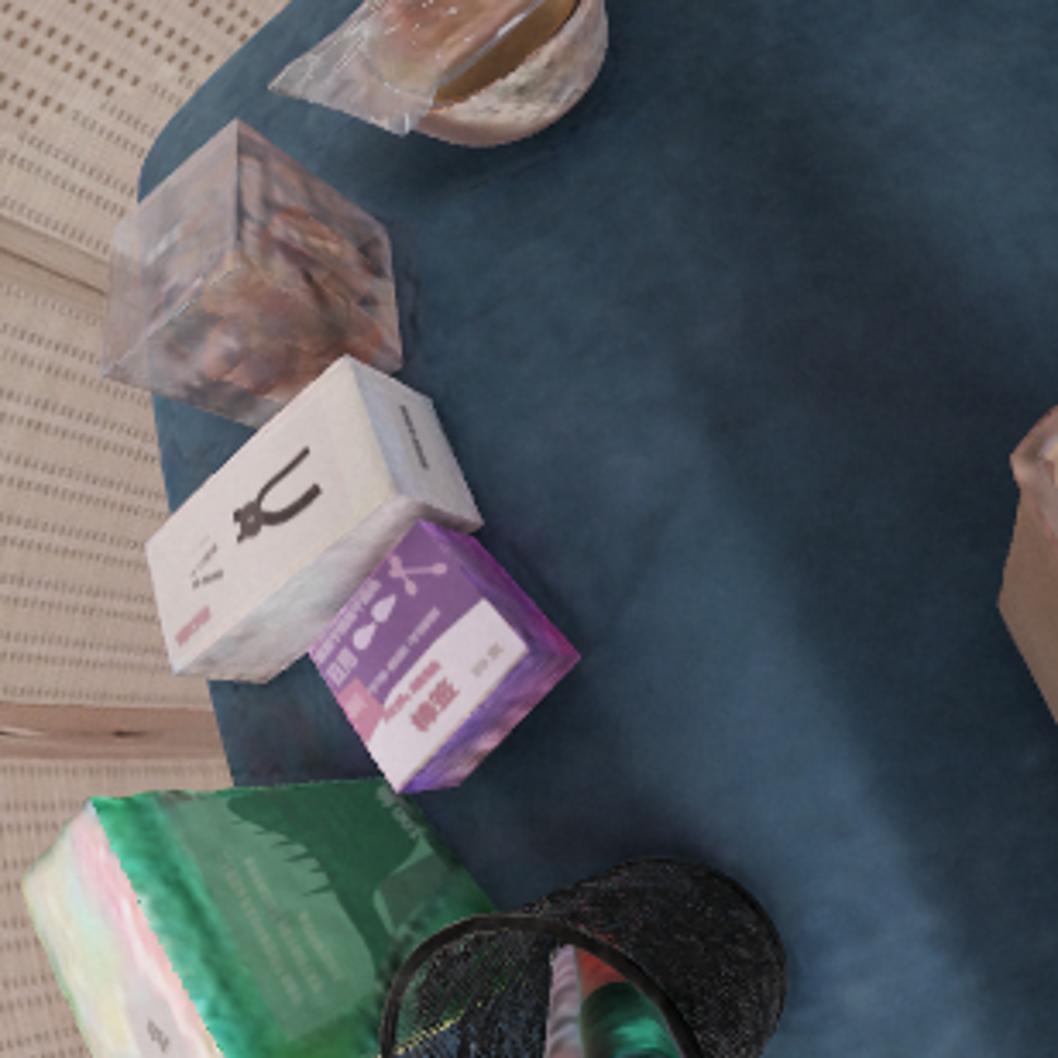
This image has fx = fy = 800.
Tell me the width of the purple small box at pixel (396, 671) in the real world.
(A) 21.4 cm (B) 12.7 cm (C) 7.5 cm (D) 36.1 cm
C
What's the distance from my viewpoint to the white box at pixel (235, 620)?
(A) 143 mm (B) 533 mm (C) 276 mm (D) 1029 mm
C
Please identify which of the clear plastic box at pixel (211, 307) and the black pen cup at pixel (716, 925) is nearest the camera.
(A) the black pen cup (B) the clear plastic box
A
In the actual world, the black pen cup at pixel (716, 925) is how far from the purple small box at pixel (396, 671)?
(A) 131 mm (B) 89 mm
A
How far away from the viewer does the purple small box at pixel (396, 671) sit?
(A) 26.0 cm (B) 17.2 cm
A
